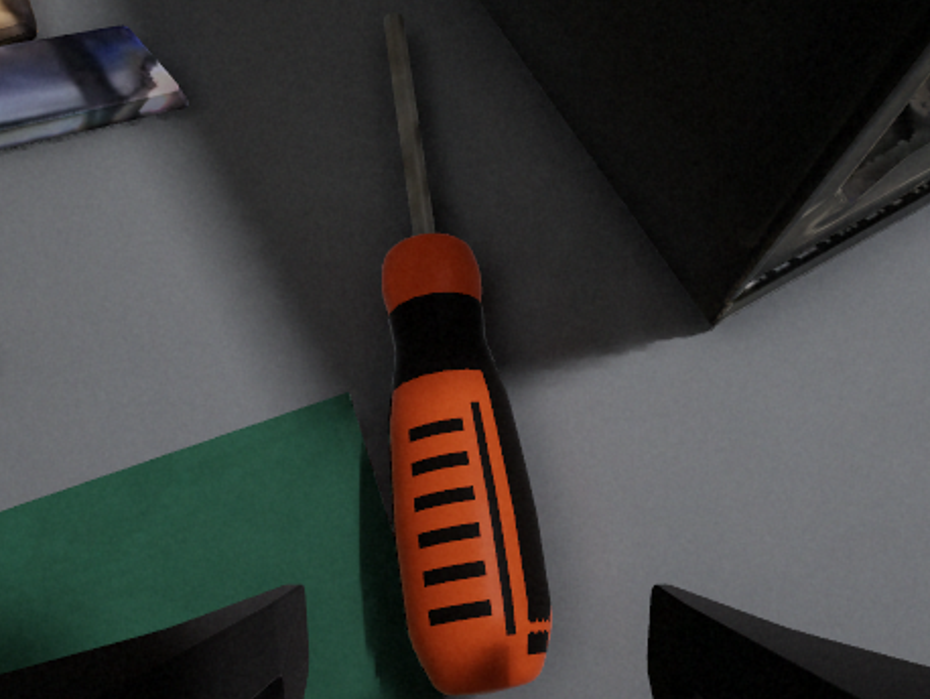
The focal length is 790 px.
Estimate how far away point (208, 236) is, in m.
0.211
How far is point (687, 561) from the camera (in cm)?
18.6
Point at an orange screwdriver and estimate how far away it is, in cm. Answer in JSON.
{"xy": [468, 531], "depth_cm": 15.6}
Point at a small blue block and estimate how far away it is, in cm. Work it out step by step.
Pixel: (102, 61)
Edges: (59, 36), (81, 131)
Size in pixels = √((81 − 59)² + (131 − 36)²) = 98 px
Physical size ≈ 2.8 cm
Distance = focal length × physical size ÷ size in pixels = 790 × 2.8 ÷ 98 = 22.6 cm
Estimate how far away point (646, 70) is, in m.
0.170
